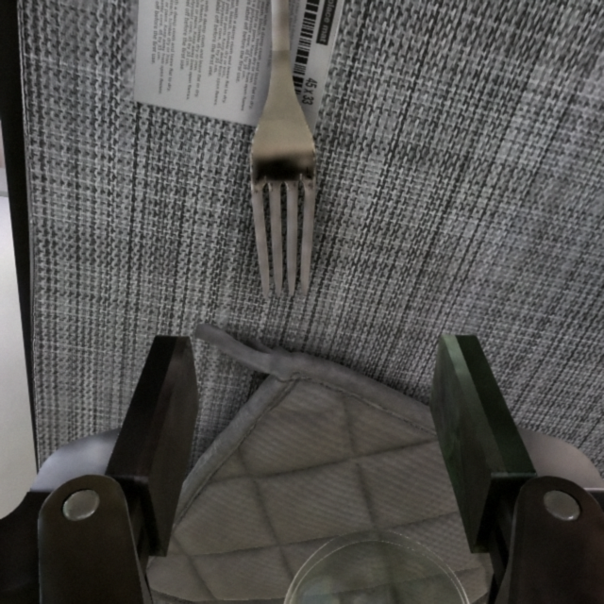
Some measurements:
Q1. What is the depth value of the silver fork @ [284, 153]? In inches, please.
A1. That's 7.5 inches.

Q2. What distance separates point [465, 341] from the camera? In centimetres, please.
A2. Estimated at 11.4 centimetres.

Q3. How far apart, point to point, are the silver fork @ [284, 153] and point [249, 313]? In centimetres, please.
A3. I get 7.1 centimetres.

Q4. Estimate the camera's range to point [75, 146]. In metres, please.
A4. The depth is 0.189 metres.

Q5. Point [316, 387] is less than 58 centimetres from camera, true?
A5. yes

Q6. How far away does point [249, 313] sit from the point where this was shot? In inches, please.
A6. Close to 9.1 inches.

